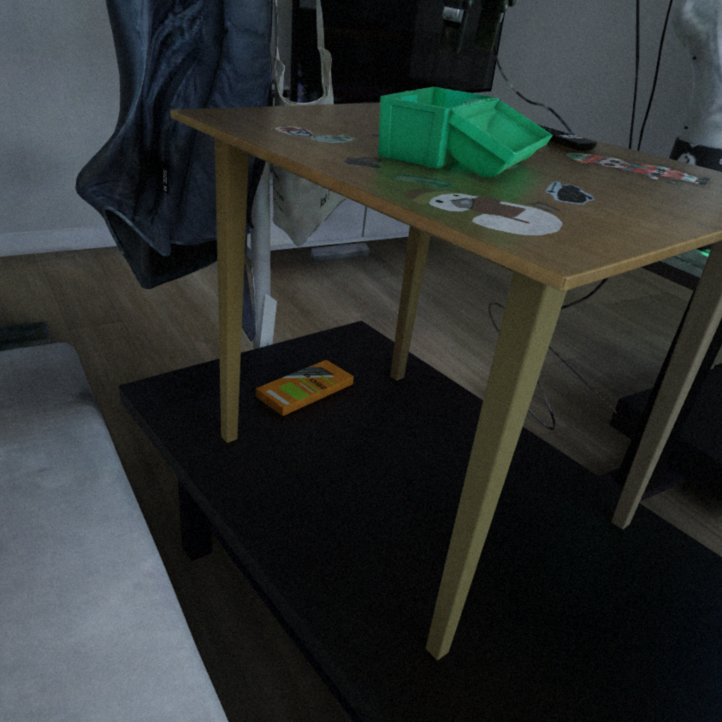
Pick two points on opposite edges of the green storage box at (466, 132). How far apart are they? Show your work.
Physical size ~ 18.1 cm
Edges: (380, 119), (543, 145)
Size in pixels = sqrt((543 - 380)**2 + (145 - 119)**2) = 165 px
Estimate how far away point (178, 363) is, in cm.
204.8
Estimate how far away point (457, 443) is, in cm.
114.4
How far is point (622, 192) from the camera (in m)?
0.650
